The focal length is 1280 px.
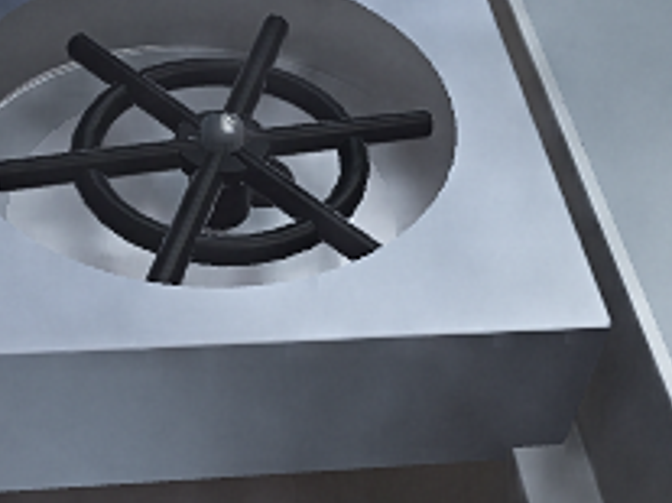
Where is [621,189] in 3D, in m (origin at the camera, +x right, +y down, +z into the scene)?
(0.066, -0.014, 0.297)

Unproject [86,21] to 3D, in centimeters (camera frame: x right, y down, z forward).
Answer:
(-6.9, -6.3, 35.7)

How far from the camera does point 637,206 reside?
0.964 feet

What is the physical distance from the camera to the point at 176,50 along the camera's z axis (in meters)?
0.373

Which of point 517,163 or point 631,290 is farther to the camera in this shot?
point 517,163

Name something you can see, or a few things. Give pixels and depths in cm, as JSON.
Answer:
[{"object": "cup rinser star", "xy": [209, 157], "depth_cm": 30.8}]

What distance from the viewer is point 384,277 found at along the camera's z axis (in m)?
0.271

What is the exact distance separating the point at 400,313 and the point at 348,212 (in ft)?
0.157

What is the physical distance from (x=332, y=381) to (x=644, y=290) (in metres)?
0.070

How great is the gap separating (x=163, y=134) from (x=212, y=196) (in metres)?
0.054

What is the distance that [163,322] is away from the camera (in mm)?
255

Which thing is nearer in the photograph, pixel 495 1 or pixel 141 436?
pixel 141 436

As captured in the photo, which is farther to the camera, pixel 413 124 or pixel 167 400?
pixel 413 124

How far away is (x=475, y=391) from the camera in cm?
27.7

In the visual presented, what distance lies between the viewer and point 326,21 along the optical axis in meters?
0.363

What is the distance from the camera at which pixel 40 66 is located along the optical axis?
0.357 metres

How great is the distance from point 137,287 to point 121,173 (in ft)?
0.173

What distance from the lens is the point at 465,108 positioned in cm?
31.4
